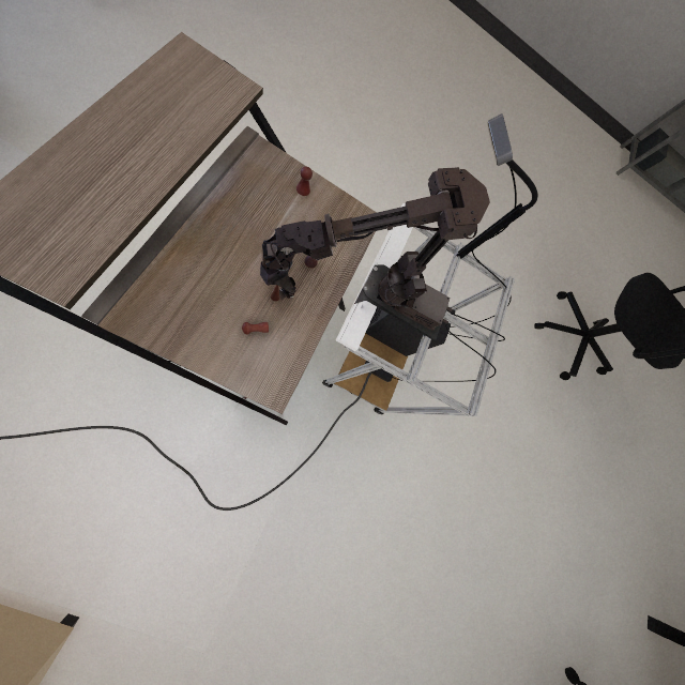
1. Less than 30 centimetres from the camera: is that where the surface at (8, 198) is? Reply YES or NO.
NO
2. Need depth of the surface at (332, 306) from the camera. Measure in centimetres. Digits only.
72.6
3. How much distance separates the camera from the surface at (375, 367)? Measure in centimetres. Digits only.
81.5
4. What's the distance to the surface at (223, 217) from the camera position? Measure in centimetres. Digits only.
69.3
